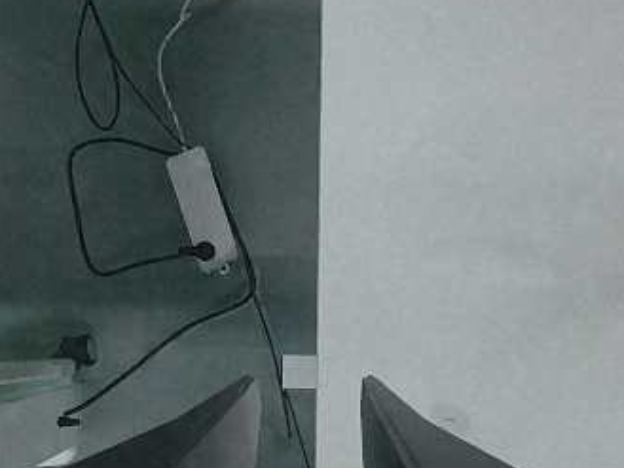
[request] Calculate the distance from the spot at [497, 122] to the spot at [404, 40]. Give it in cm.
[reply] approx 8.3 centimetres
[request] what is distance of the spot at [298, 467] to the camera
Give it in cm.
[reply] Close to 103.9 centimetres.
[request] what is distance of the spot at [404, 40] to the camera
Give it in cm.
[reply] The camera is 38.0 centimetres from the spot at [404, 40].
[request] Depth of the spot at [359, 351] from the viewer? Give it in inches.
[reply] Somewhere near 13.4 inches.
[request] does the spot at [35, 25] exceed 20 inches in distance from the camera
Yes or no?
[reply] yes
